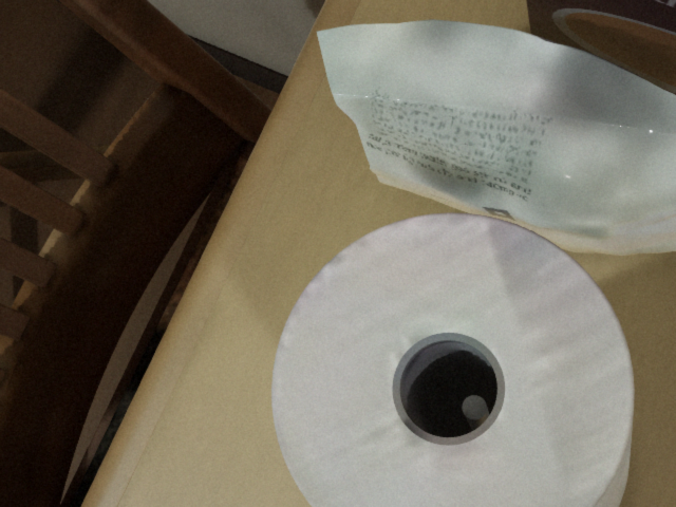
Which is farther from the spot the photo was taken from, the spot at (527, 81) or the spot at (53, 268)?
spot at (53, 268)
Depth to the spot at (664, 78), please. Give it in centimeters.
81.7
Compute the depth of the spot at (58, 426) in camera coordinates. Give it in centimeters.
121.7
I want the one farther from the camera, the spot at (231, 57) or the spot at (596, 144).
spot at (231, 57)
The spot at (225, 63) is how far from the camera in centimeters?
171.1
